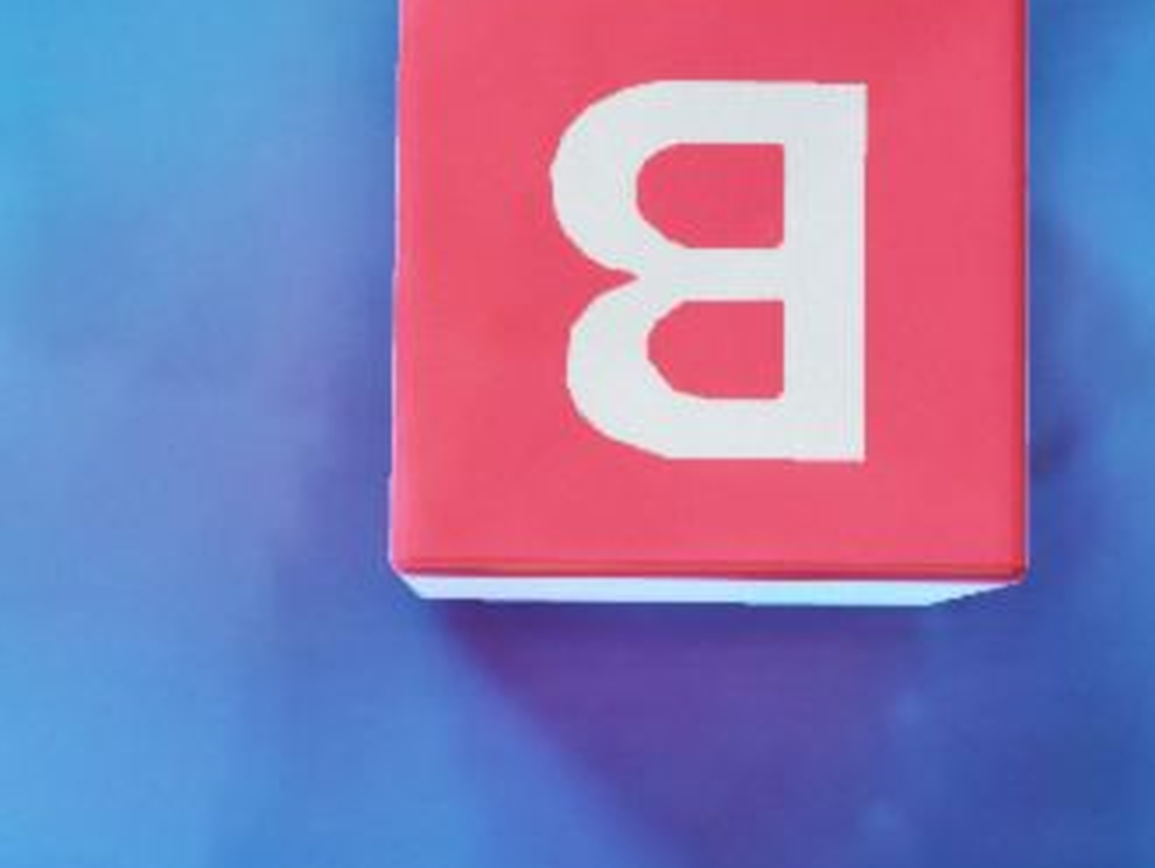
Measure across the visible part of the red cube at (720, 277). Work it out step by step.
Real size ≈ 3.0 cm
Edge pixels: (395, 272), (1028, 282)
Size in pixels = sqrt((1028 - 395)^2 + (282 - 272)^2) = 633 px
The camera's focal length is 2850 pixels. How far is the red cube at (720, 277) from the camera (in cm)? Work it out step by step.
Depth = focal length * real size / size in pixels = 2850 * 3.0 / 633 = 13.5 cm
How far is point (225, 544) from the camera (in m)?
0.163
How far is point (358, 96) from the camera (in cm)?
16.5
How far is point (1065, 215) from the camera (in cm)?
16.5
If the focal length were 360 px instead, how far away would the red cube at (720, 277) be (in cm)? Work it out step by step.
Depth = focal length * real size / size in pixels = 360 * 3.0 / 633 = 1.7 cm
